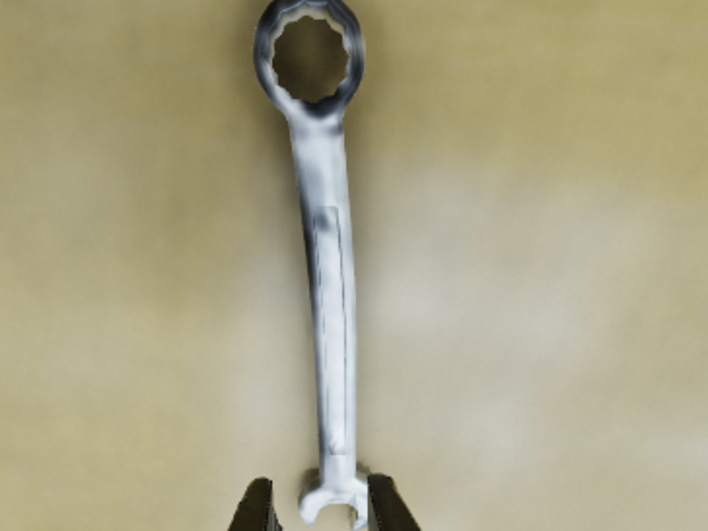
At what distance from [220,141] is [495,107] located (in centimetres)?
6.4

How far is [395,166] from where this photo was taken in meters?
0.110

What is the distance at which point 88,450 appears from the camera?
0.470 ft

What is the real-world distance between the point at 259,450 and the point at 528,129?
0.130 meters

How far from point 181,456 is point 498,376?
0.113 m

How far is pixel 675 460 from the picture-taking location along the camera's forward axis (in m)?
0.170

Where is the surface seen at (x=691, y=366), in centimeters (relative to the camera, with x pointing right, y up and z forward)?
(10.0, -3.2, 15.0)

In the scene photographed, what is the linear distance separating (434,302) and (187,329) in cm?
7.4

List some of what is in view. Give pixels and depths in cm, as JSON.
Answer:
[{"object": "silver combination wrench", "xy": [323, 135], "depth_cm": 9.2}]

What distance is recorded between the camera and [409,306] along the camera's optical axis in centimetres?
12.9

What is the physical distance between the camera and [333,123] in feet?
0.300

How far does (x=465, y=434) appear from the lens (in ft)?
0.511

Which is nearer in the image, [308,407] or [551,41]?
[551,41]

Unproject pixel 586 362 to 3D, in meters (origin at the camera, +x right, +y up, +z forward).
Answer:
(0.068, -0.031, 0.145)

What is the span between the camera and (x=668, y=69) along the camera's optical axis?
4.25 inches

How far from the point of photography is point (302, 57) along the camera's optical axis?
0.097m
